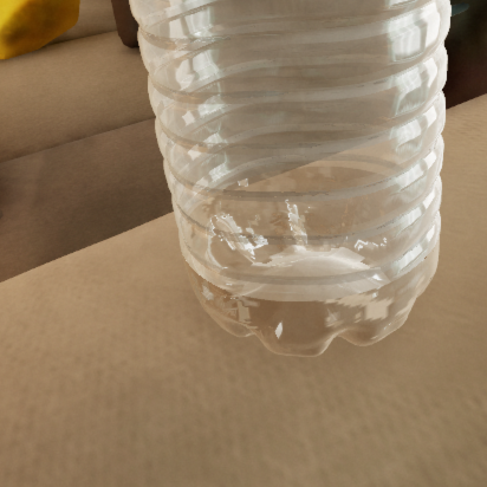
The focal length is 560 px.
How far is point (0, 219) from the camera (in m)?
0.66
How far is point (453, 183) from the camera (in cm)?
19.1
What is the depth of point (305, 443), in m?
0.12
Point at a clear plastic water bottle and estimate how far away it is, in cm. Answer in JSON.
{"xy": [259, 180], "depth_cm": 10.1}
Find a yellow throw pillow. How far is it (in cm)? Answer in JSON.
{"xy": [40, 2], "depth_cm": 111.5}
